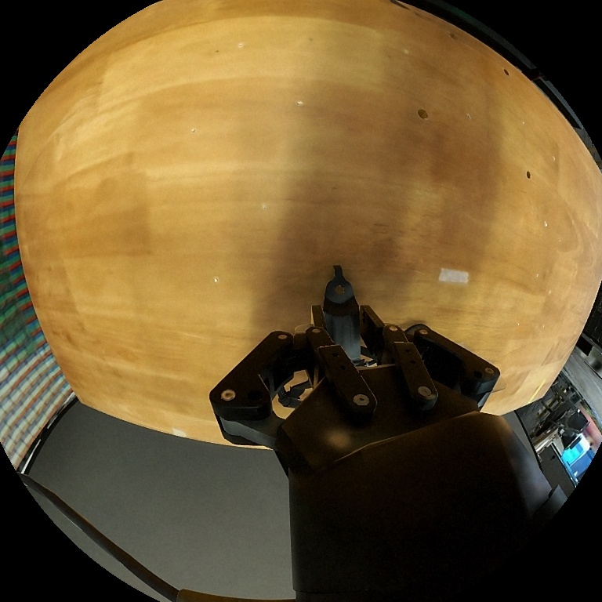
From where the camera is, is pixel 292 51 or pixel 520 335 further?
pixel 520 335

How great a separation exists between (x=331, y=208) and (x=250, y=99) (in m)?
0.11

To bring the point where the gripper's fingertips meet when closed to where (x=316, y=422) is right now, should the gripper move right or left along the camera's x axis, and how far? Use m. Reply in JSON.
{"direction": "left", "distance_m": 0.024}

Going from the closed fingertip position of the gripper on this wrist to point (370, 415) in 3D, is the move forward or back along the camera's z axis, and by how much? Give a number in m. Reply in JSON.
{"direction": "back", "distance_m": 0.104}

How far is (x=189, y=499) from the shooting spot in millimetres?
363

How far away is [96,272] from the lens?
0.576 ft

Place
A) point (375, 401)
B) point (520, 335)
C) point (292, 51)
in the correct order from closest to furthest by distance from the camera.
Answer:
1. point (375, 401)
2. point (292, 51)
3. point (520, 335)

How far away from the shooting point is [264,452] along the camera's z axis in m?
0.54

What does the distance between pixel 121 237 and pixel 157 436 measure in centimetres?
61.7

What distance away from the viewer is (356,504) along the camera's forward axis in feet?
0.10

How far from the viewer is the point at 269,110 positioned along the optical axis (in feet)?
0.42

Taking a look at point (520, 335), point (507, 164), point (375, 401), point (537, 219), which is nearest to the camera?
point (375, 401)

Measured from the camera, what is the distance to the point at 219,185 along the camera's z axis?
0.15 metres

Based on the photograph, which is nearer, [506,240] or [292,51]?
[292,51]

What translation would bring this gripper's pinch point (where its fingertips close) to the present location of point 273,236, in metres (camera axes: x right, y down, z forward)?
(-0.051, -0.063, 0.002)

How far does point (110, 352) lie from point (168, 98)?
29.4cm

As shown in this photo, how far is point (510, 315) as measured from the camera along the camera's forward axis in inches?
8.62

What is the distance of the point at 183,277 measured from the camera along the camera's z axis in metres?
0.18

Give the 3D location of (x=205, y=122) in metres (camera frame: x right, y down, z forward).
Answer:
(-0.074, -0.138, 0.129)

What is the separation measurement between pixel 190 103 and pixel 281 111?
77mm

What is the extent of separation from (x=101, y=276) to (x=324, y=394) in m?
0.25

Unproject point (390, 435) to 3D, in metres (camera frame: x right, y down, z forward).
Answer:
(0.029, 0.044, 0.061)

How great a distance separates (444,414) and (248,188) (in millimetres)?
181

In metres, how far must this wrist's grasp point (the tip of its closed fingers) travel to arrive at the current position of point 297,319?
0.05

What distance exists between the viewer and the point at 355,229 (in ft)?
0.57

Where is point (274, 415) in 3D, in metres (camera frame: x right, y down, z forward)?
(-0.010, 0.043, 0.079)
